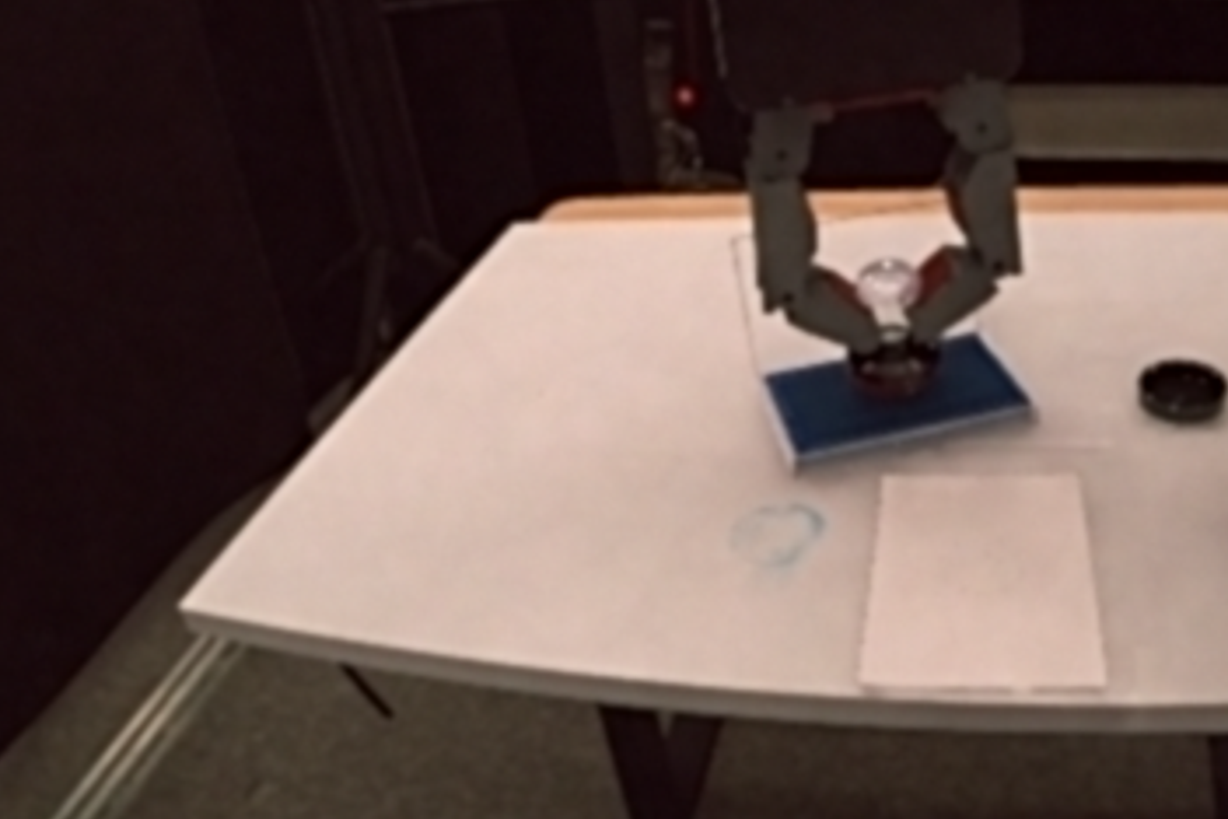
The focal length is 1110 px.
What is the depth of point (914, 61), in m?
0.510
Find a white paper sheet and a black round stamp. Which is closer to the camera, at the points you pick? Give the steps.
White paper sheet: at (998, 561), depth: about 48.7 cm
Black round stamp: at (900, 278), depth: about 56.8 cm
Comparison: 48.7 < 56.8
Closer: white paper sheet
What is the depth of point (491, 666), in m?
0.478
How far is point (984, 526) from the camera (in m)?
0.511
